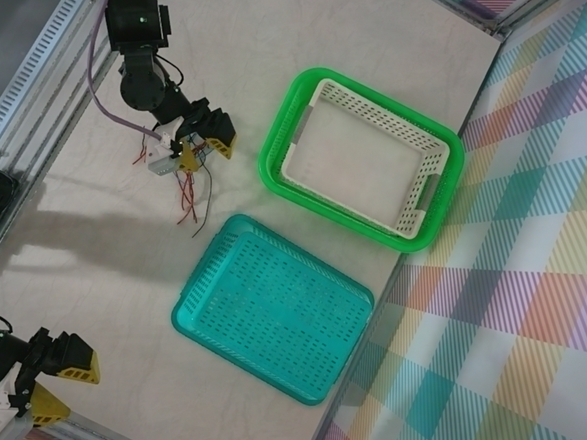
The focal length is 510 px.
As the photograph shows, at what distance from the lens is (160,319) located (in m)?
0.990

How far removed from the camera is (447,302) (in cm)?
86.1

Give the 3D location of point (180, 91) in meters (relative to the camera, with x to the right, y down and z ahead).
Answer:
(-0.169, -0.191, 0.751)

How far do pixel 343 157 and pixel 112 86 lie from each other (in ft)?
1.588

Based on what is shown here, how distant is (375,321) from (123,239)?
54.4 centimetres

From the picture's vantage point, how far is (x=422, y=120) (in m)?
1.009

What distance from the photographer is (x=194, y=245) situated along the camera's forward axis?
1.011 meters

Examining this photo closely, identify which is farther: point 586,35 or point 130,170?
point 130,170

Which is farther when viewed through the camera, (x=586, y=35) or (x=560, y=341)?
(x=586, y=35)

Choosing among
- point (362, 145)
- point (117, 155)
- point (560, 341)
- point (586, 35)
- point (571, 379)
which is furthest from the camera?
point (362, 145)

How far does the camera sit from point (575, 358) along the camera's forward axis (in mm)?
554

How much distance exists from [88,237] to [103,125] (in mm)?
221

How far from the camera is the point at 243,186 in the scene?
1.037m

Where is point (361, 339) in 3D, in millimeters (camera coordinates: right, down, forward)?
(144, 257, 1112)

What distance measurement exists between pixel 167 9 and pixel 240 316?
518 mm

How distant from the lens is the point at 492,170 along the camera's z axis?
0.940m

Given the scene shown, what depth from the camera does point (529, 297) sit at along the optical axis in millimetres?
672
